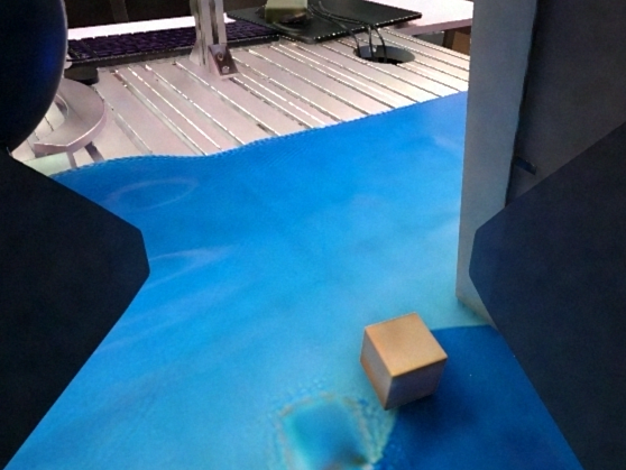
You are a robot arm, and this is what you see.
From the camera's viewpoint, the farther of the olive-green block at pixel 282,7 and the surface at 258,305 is the olive-green block at pixel 282,7.
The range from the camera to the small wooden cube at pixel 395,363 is 19.9 cm.
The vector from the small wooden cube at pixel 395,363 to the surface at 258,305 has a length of 9.7 cm.
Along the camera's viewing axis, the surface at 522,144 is 16.2 cm out.
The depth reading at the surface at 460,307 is 26.8 cm.
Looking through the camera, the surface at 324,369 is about 22.7 cm away.
